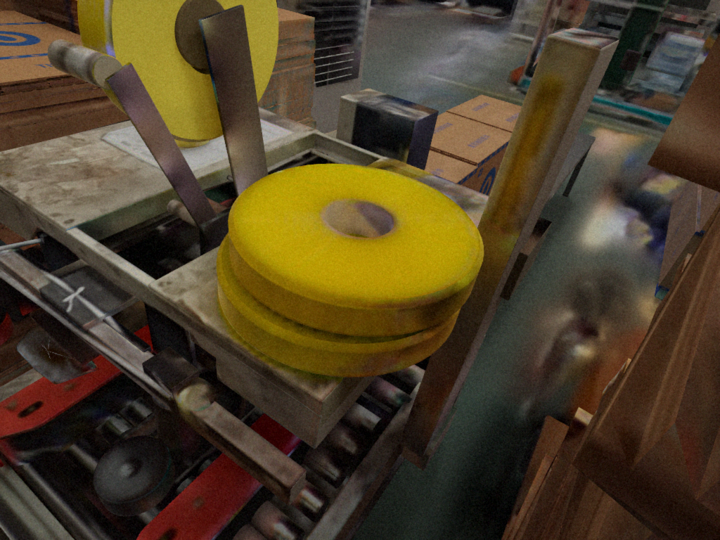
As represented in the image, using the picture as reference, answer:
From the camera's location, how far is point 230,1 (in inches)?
20.73

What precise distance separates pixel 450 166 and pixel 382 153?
0.435 m

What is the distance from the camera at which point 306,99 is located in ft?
5.514

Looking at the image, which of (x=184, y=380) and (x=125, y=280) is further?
(x=125, y=280)

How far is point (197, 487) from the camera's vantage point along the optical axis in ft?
2.332

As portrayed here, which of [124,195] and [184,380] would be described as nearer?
[184,380]

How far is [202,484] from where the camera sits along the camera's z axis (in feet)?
2.350

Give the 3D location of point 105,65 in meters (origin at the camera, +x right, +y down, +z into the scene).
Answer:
(-0.240, -0.194, 0.428)

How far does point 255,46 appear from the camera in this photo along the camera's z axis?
0.585 metres

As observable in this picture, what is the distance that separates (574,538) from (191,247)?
2.090 ft

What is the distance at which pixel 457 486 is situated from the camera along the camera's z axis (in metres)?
1.384

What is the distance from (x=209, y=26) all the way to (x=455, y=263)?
1.215ft

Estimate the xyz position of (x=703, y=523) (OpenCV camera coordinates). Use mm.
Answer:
(110, 82, 146)

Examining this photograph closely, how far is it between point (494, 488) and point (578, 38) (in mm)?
1306

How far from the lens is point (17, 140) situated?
3.246 feet

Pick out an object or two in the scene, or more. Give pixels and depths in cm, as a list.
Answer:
- large yellow tape roll (275, 244): 45.7 cm
- flat cardboard box (31, 84): 96.7 cm

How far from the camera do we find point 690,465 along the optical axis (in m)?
0.113

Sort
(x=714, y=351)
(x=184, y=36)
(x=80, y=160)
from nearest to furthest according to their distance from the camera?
1. (x=714, y=351)
2. (x=184, y=36)
3. (x=80, y=160)
